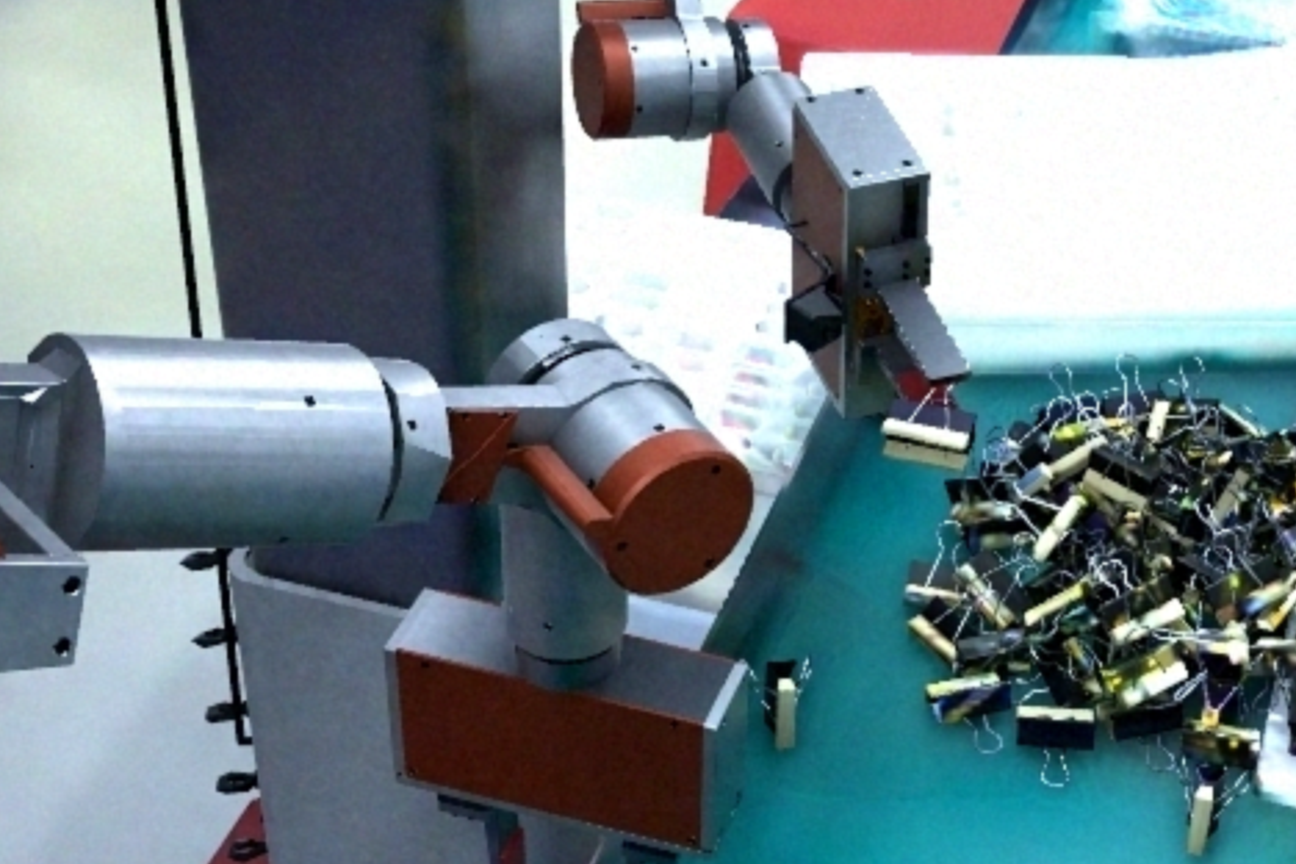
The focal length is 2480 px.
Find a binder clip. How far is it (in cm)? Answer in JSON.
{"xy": [1139, 483], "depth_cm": 144.3}
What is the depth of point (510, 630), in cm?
105.2
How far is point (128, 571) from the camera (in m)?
2.47
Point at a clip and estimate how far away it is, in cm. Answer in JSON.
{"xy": [954, 433], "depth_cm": 120.1}
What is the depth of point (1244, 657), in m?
1.31
